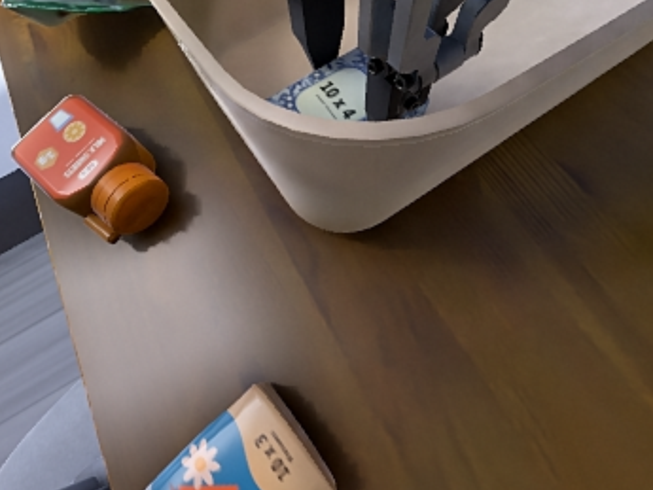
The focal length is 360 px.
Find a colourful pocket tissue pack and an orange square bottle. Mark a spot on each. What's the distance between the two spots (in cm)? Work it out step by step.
Colourful pocket tissue pack: at (254, 487), depth ≈ 13.5 cm
Orange square bottle: at (53, 154), depth ≈ 19.3 cm
Difference in the image plane ≈ 17.3 cm
Depth difference = 19.3 - 13.5 = 5.8 cm
Distance = √(difference in the image plane² + depth difference²) = √(17.3² + 5.8²) = 18.2 cm
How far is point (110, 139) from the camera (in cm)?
19.1
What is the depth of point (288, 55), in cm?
24.3
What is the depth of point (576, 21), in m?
0.220
